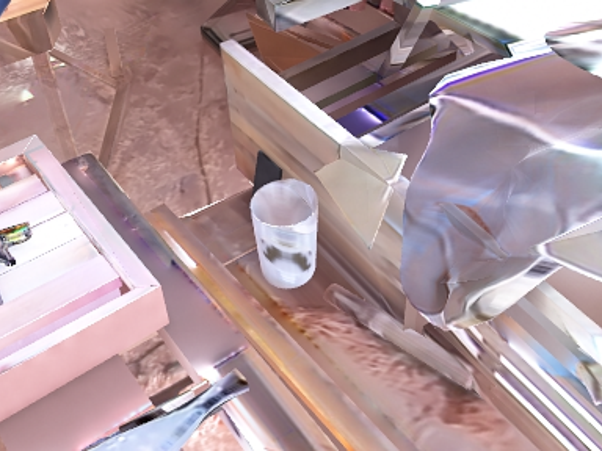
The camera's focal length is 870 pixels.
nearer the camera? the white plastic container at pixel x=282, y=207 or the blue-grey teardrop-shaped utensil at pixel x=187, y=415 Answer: The blue-grey teardrop-shaped utensil.
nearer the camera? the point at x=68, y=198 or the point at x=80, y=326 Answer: The point at x=80, y=326.
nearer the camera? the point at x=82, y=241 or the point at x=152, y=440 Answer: The point at x=152, y=440.
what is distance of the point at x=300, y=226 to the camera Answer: 1.62 m.
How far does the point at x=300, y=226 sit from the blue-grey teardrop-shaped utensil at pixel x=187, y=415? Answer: 0.43 m.
